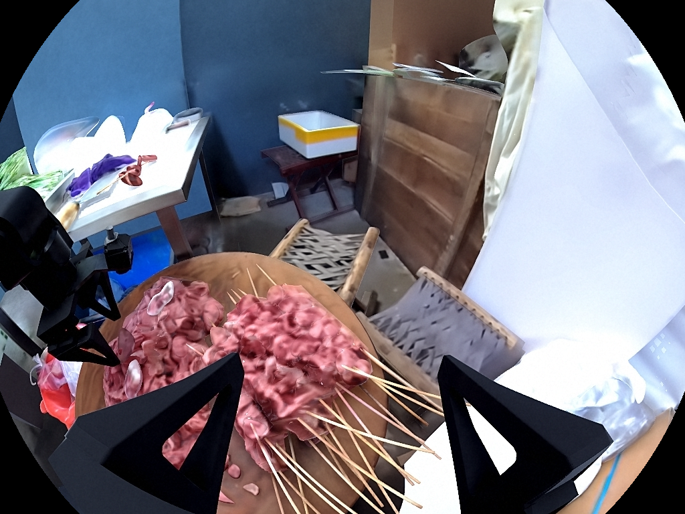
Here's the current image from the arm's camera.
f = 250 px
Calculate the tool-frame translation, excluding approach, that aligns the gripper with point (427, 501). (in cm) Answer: right by 12.3 cm and down by 32.5 cm
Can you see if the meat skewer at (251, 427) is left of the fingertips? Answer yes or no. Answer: yes
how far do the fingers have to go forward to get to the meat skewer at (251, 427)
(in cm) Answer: 4.0 cm
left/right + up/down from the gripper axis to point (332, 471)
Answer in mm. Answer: left by 10 mm and down by 194 mm
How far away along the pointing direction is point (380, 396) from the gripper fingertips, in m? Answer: 0.109 m
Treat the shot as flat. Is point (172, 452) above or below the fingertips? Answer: below
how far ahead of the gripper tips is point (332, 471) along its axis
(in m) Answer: 0.026 m
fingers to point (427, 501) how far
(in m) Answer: 0.348 m
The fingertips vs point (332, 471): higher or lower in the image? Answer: higher
